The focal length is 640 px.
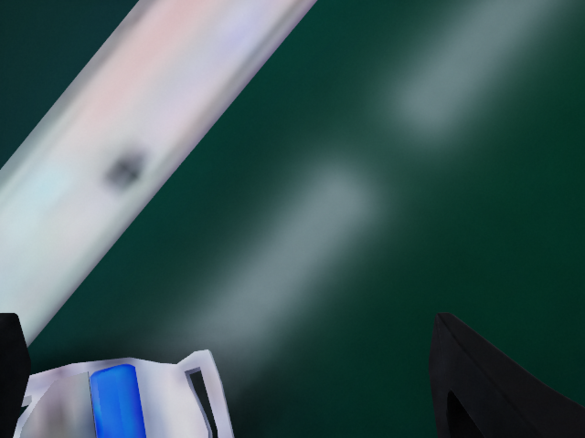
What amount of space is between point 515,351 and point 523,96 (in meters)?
0.078

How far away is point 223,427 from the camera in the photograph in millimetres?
179

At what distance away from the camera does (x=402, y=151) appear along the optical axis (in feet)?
0.638

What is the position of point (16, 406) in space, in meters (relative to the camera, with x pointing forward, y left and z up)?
(0.120, 0.051, -0.035)

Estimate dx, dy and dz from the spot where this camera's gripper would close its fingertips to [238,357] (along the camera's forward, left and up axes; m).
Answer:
(0.074, 0.004, -0.020)

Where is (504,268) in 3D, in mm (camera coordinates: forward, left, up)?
(197, -65, -15)

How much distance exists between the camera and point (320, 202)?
195 mm

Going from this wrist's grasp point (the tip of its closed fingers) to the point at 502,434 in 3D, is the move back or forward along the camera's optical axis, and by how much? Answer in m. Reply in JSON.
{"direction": "back", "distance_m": 0.039}

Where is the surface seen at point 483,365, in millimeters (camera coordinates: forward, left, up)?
(94, -28, -22)

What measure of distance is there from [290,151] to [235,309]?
0.167 feet

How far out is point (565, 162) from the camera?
0.195 metres

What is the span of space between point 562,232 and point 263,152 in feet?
0.308

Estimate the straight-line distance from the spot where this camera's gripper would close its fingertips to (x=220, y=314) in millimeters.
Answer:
74

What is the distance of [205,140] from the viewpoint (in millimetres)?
194

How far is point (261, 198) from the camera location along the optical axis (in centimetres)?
19.5

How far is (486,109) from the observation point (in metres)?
0.194

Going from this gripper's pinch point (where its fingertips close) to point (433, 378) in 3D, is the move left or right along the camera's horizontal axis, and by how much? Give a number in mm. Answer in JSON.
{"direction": "right", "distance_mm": 39}

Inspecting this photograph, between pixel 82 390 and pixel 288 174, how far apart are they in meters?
0.086

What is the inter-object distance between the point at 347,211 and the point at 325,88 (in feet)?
0.123

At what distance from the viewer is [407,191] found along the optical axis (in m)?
0.195

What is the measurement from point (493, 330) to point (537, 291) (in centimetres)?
1.8

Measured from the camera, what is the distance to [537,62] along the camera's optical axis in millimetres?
193
